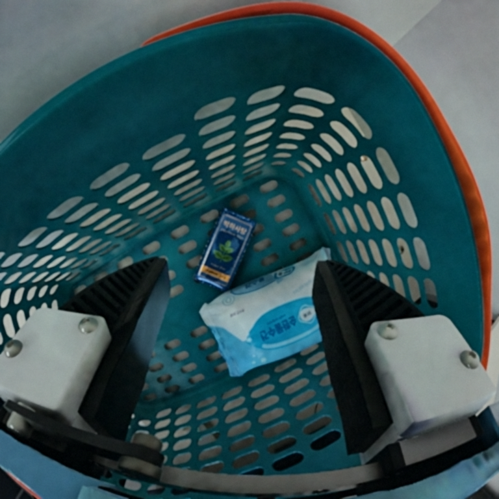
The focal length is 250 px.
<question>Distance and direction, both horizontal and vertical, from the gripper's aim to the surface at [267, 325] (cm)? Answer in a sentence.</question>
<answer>Aligning the claw with the surface at [267, 325] in the gripper's frame takes 1.9 centimetres right and 9.4 centimetres down.</answer>
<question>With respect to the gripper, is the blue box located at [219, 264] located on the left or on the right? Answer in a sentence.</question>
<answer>For alignment with the blue box located at [219, 264], the direction of travel is left.</answer>
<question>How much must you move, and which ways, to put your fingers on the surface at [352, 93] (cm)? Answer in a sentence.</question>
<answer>Expressed in the hand's own frame, the displacement to the surface at [352, 93] is 6.3 centimetres right, 10.0 centimetres up and 3.5 centimetres forward.</answer>
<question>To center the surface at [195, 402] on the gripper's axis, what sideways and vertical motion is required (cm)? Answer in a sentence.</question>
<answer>To center the surface at [195, 402] on the tool axis, the gripper moves 6.0 centimetres left and 20.1 centimetres down.</answer>
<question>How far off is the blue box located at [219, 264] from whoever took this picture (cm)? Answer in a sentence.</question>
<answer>Along the camera's viewing axis, the blue box located at [219, 264] is 24.7 centimetres out.</answer>
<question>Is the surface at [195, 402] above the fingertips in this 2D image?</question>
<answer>No.</answer>
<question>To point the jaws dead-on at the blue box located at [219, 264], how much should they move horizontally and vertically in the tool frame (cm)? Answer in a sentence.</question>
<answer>The sideways and vertical offset from the gripper's axis to the blue box located at [219, 264] is 2.9 centimetres left and 5.1 centimetres down.</answer>
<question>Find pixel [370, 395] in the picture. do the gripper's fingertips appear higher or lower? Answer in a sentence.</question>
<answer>In the picture, the gripper's fingertips appear higher than pixel [370, 395].</answer>
